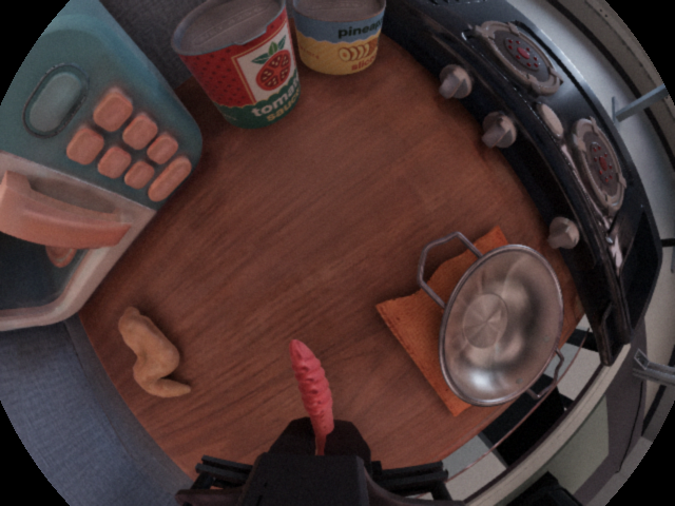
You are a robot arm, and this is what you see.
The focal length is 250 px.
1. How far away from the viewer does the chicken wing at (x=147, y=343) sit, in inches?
Close to 5.2 in.
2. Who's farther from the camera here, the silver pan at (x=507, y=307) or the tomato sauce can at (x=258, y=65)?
My answer is the silver pan.
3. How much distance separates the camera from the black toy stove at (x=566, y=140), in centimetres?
That's 12.2 cm.
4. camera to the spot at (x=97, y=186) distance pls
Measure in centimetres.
I'd estimate 9.1 cm.
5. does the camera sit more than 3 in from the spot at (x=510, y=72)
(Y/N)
Y
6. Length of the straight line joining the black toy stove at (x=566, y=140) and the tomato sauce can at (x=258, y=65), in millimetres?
Close to 215 mm.
